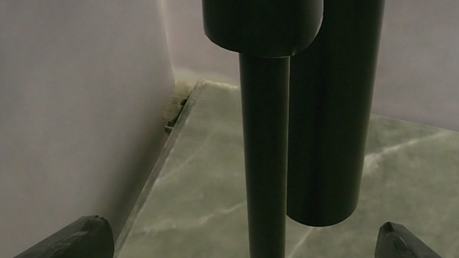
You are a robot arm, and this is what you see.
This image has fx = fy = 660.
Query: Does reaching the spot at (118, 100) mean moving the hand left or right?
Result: left
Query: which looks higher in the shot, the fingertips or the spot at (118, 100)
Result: the spot at (118, 100)
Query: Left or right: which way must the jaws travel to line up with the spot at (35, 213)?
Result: left
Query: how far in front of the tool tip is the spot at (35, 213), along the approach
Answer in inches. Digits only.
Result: 5.1
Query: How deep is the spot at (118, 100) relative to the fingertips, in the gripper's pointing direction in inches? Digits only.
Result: 8.9
